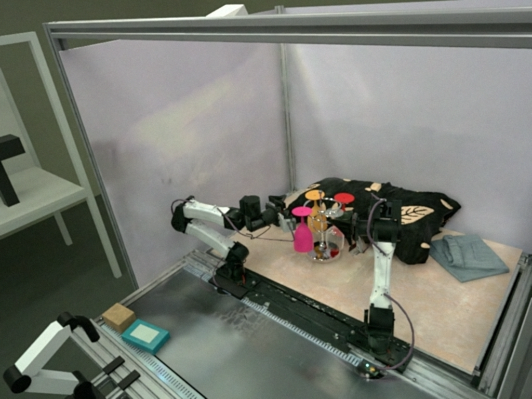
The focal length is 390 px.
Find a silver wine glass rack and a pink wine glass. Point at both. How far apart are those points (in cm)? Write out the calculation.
Silver wine glass rack: at (322, 256), depth ≈ 161.9 cm
Pink wine glass: at (304, 237), depth ≈ 153.2 cm
Difference in the image plane ≈ 12.4 cm
Depth difference = 161.9 − 153.2 = 8.7 cm
Straight-line distance = √(difference in the image plane² + depth difference²) = √(12.4² + 8.7²) = 15.1 cm
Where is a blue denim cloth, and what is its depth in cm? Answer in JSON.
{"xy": [464, 266], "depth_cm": 149.1}
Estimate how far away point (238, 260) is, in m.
1.481
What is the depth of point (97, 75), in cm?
125.1
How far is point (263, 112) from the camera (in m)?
1.916
